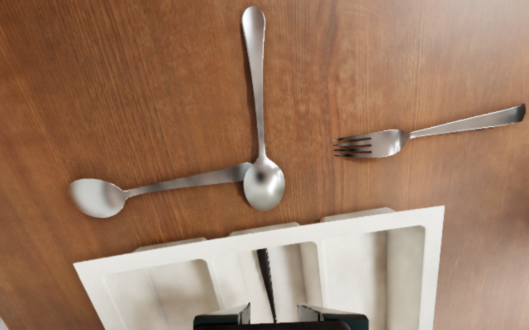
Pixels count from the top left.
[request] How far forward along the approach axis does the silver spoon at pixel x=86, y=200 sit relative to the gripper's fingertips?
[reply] About 5.5 centimetres.
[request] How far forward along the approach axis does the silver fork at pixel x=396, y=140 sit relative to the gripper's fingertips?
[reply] About 5.1 centimetres.
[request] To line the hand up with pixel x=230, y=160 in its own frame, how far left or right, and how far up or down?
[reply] 4.1 centimetres to the left; 11.5 centimetres up.
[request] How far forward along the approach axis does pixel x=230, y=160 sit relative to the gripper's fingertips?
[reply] About 6.7 centimetres.
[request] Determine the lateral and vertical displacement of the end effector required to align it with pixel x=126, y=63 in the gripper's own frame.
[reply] 12.7 centimetres to the left; 19.7 centimetres up.
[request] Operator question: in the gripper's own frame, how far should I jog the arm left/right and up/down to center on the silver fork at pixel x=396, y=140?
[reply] 11.7 centimetres to the right; 13.2 centimetres up.
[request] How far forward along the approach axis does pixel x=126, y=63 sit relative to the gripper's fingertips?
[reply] About 3.0 centimetres.
